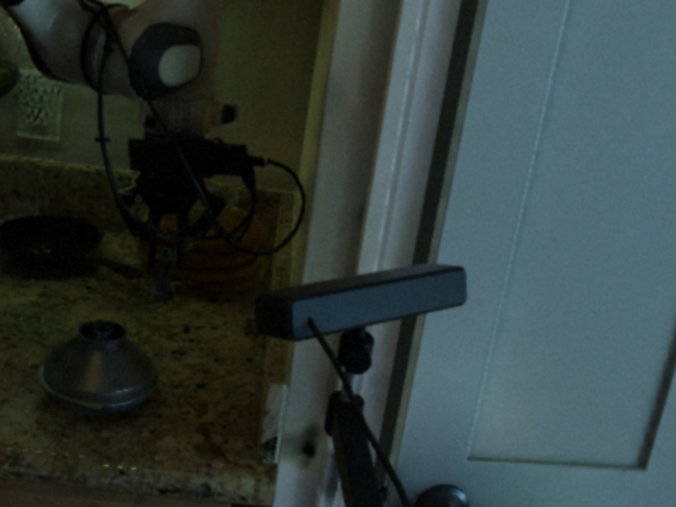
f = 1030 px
I'm checking: point (139, 341) further than 2900 mm from the camera? Yes or no?
no
I'm checking: the small black frying pan at (39, 242) further than 3100 mm from the camera? Yes or no?
no
I'm checking: point (26, 393) further than 3000 mm from the camera? Yes or no?
no
